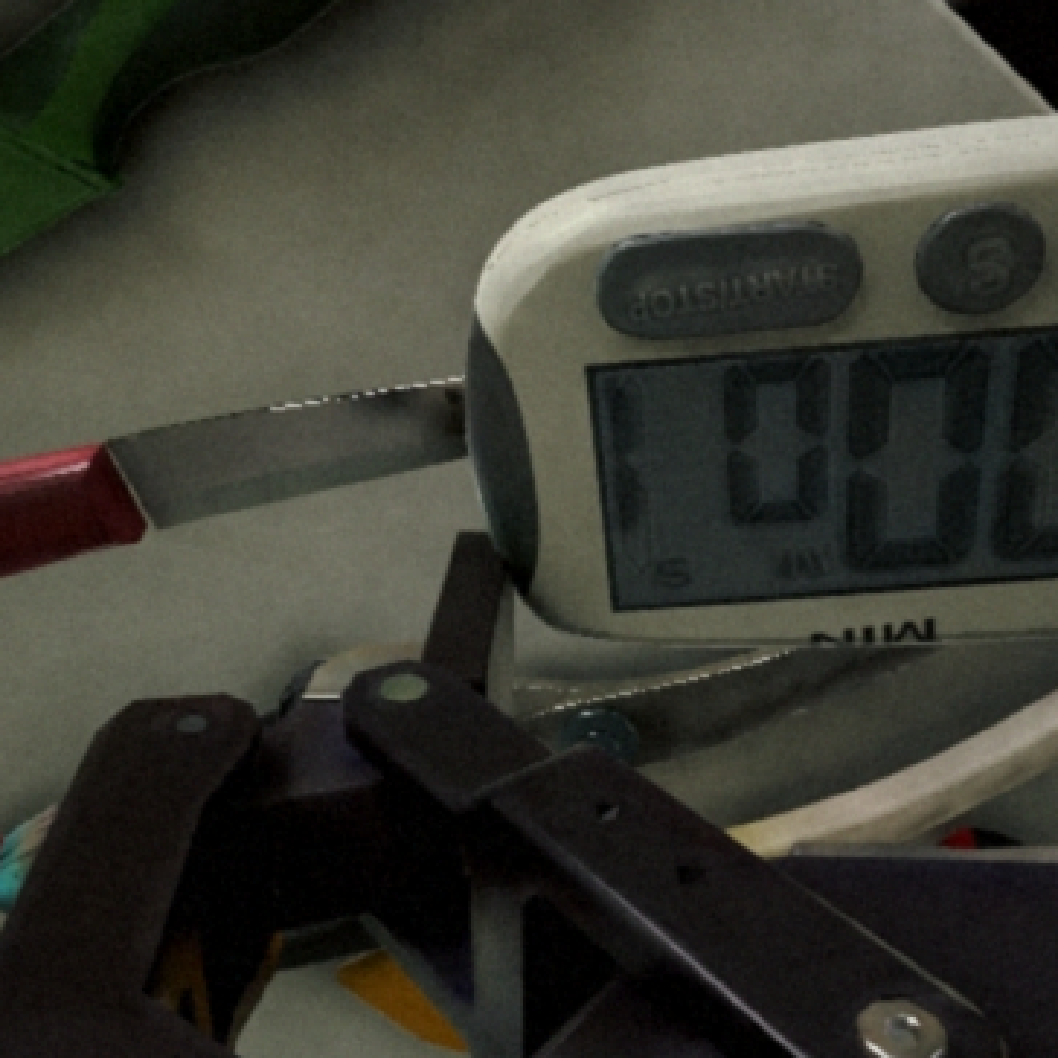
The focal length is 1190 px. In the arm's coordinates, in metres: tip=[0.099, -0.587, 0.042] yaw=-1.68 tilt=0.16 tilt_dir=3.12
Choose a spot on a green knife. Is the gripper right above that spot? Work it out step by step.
Green knife: pixel (62, 94)
Where the gripper would land: (761, 371)
Error right in the picture ≈ -0.114 m
Error up in the picture ≈ 0.050 m
Picture right, in the arm's axes = (cos(yaw), sin(yaw)) = (cos(-1.68), sin(-1.68)) = (-0.109, -0.994)
Picture up, in the arm's axes = (-sin(yaw), cos(yaw)) = (0.994, -0.109)
Move = error right × picture right + error up × picture up = -0.114 × (-0.109, -0.994) + 0.050 × (0.994, -0.109) = (0.062, 0.108) m
Target = tip + move = (0.099, -0.587) + (0.062, 0.108) = (0.161, -0.479) m
Length of the move = √(0.062² + 0.108²) = 0.125 m
Lined up (within 0.02 m)? 0.125 ≥ 0.02, so no
